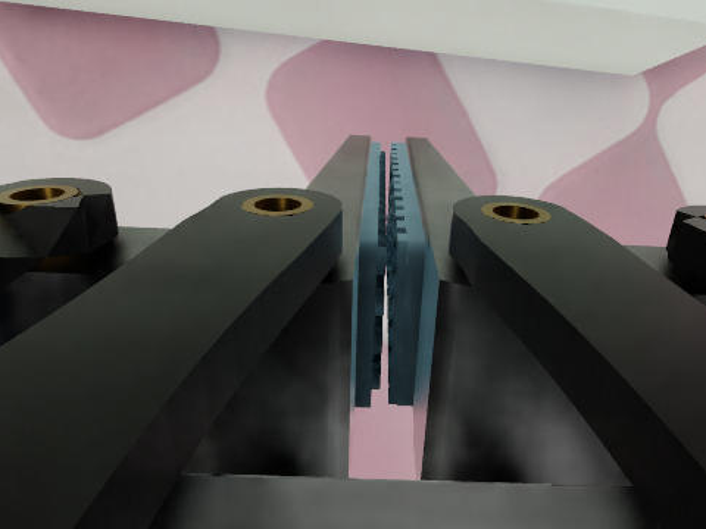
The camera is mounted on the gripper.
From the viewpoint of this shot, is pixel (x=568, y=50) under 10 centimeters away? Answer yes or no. no
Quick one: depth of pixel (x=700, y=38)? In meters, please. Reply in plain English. From where the picture was taken, pixel (x=700, y=38) is about 0.165 meters away.
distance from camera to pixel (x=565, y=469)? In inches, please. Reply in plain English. In camera coordinates, pixel (x=565, y=469) has a depth of 1.9 inches.
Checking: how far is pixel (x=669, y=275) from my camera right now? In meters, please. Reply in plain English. The distance between the lens and pixel (x=669, y=275) is 0.045 meters.
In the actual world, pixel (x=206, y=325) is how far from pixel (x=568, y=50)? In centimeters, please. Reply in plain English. The distance of pixel (x=206, y=325) from pixel (x=568, y=50) is about 19.6 centimeters.
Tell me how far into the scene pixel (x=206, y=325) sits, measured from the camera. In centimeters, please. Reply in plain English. From the lens, pixel (x=206, y=325) is about 2.7 centimeters away.
